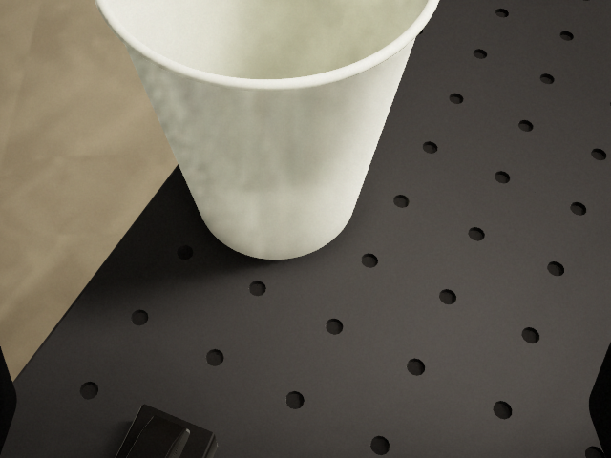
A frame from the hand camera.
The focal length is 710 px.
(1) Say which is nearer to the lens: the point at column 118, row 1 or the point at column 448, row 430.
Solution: The point at column 118, row 1
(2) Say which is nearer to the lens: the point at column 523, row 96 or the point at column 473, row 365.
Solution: The point at column 473, row 365
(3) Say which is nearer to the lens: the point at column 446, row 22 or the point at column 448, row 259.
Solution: The point at column 448, row 259
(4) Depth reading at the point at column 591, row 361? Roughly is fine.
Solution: 0.24 metres
